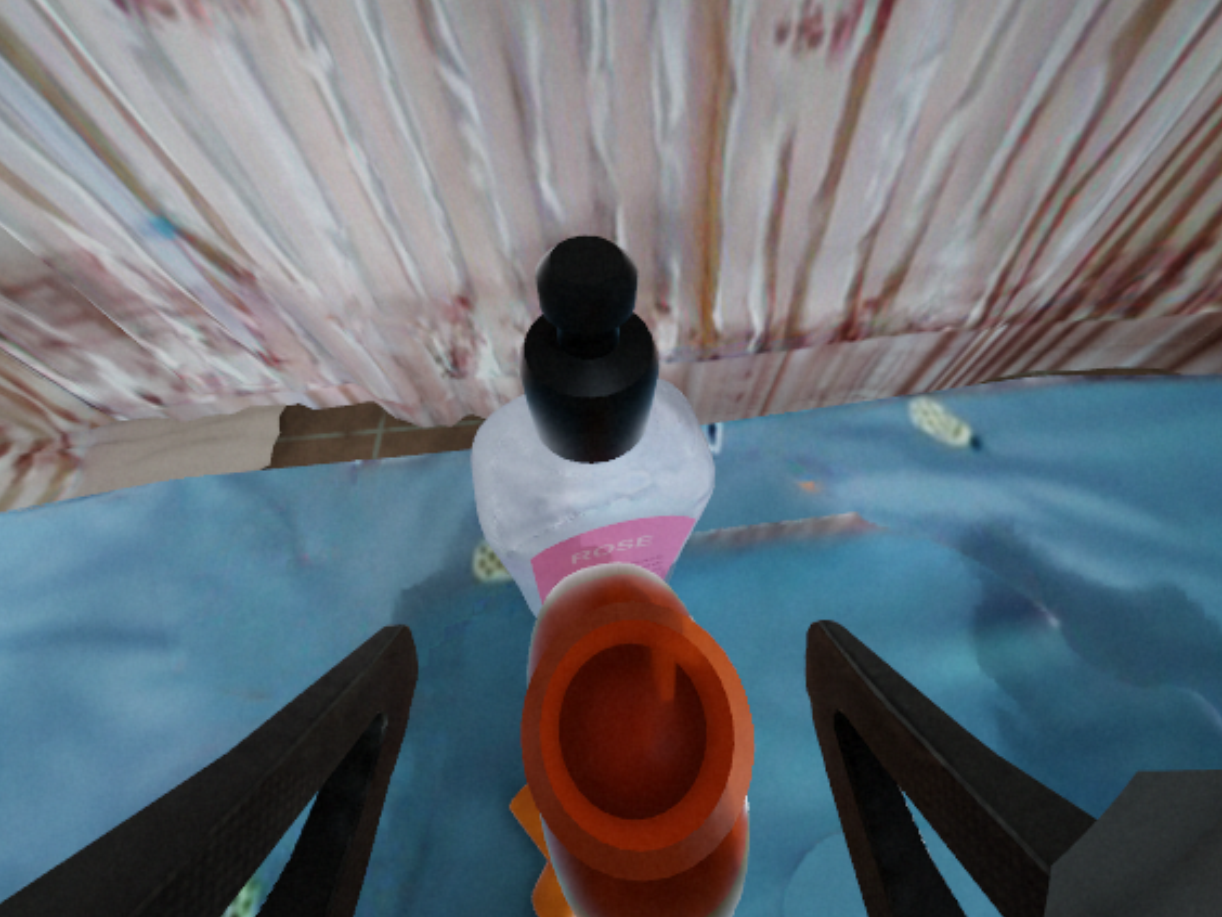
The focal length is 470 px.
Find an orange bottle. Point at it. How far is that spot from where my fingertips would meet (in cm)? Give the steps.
Where the fingertips would meet: at (609, 645), depth ≈ 9.7 cm
Orange bottle: at (629, 785), depth ≈ 6.0 cm
Ahead = object depth - fingertip depth = 6.0 - 9.7 = -3.7 cm
Right of the fingertips ≈ 0.2 cm
Down from the fingertips ≈ 0.1 cm
Total distance = √(ahead² + right² + down²) = √((-3.7)² + 0.2² + 0.1²) = 3.7 cm
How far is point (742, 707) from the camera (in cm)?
4.9
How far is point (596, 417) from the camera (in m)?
0.105
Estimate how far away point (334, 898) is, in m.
0.071
